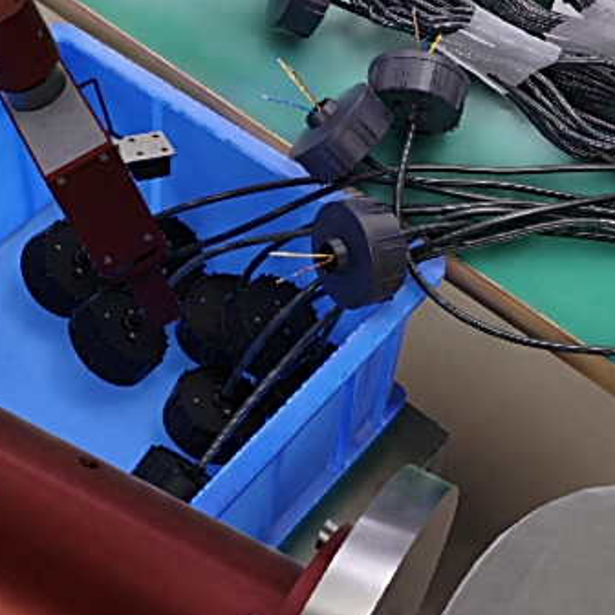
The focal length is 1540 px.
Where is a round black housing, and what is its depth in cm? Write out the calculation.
Position in the image: (372, 273)
Opposite edges: (336, 199), (404, 279)
Apparent size = sqrt((404 - 336)^2 + (279 - 199)^2) = 105 px
Real size ≈ 6.6 cm
Depth = focal length * real size / apparent size = 1540 * 6.6 / 105 = 96.8 cm
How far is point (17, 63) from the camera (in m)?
0.863
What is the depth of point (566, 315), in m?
1.002
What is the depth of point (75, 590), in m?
0.423
